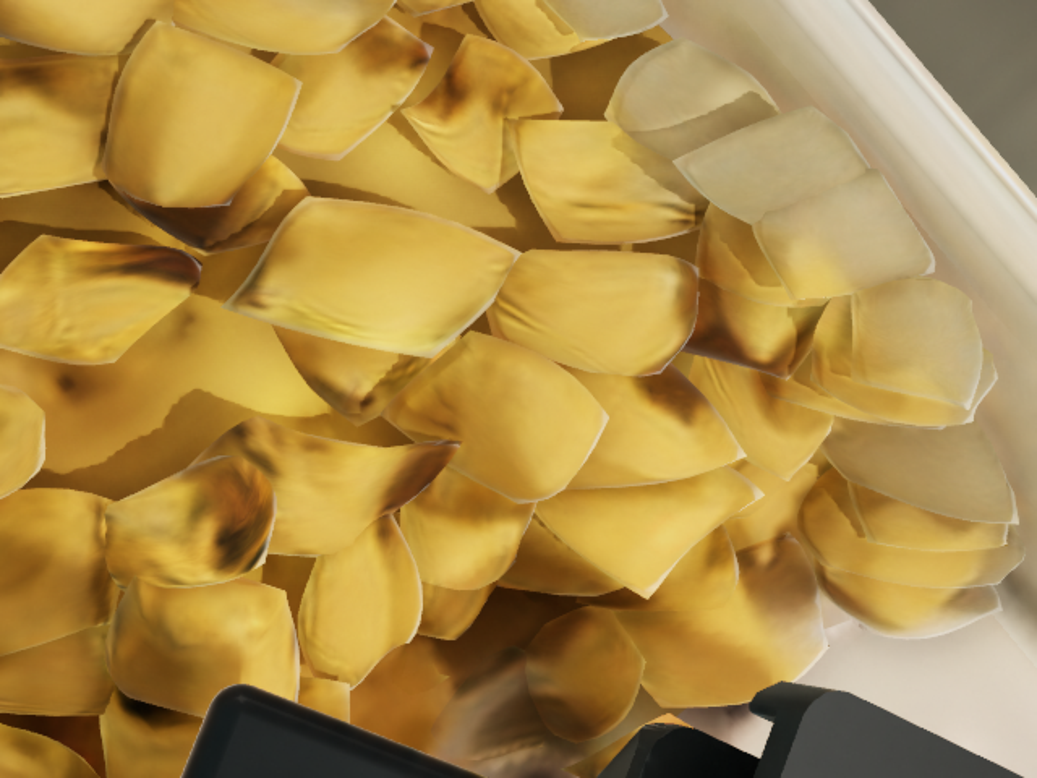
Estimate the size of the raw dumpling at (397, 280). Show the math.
Physical size ≈ 3.4 cm
Opposite edges: (266, 248), (490, 304)
Apparent size = sqrt((490 - 266)^2 + (304 - 248)^2) = 231 px
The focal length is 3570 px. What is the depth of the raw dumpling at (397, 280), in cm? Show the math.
Depth = focal length * physical size / apparent size = 3570 * 3.4 / 231 = 52.5 cm
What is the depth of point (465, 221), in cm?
54.4
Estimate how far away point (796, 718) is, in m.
0.456
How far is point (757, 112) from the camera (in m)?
0.524
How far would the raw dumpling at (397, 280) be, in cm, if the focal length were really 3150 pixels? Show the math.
Depth = focal length * physical size / apparent size = 3150 * 3.4 / 231 = 46.4 cm
